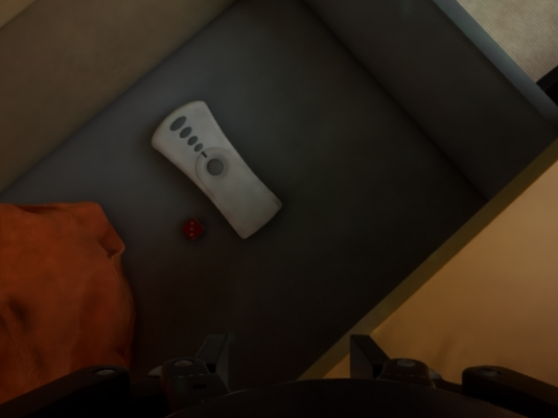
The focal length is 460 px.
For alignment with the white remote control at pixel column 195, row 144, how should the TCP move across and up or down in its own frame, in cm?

left 7.3 and up 12.1

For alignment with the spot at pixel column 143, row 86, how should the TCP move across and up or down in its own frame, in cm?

left 13.1 and up 18.5

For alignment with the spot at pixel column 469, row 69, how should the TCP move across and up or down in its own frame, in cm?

right 13.0 and up 15.6

